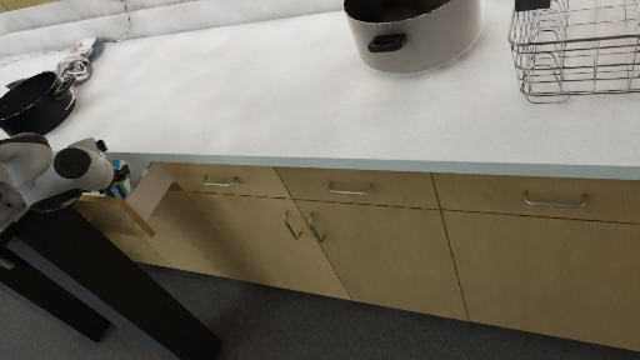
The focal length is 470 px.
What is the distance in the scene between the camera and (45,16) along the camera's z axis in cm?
191.7

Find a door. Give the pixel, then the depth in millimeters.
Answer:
[418, 281], 1336 millimeters

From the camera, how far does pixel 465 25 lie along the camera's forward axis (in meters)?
1.016

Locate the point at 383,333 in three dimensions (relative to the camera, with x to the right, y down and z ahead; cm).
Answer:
(21.5, 52.2, 161.3)

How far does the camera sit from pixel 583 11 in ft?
3.368

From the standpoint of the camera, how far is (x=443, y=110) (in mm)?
967

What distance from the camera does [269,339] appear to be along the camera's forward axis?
1.745 m

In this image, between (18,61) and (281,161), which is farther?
(18,61)

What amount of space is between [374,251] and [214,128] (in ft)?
1.766

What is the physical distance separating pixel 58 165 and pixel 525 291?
112.5 centimetres

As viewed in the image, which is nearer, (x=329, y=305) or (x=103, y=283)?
(x=103, y=283)

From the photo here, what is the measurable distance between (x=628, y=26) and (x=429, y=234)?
1.947 ft

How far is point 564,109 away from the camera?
86.1cm

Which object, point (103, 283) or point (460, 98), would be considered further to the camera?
point (103, 283)

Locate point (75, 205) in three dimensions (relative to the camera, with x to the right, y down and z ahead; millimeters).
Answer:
(-679, 71, 1315)

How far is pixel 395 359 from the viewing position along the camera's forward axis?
153.9cm

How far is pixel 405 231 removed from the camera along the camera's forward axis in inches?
45.68

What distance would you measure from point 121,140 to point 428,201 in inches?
33.89
